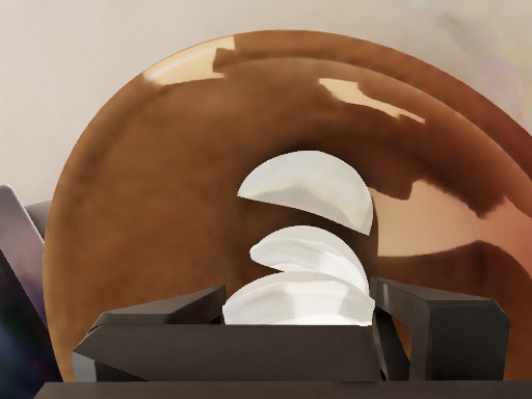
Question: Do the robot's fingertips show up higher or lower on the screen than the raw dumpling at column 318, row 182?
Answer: lower

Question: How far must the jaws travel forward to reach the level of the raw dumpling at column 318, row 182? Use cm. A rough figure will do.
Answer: 4 cm

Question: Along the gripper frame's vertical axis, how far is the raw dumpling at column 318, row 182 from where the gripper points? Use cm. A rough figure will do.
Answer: up: 4 cm

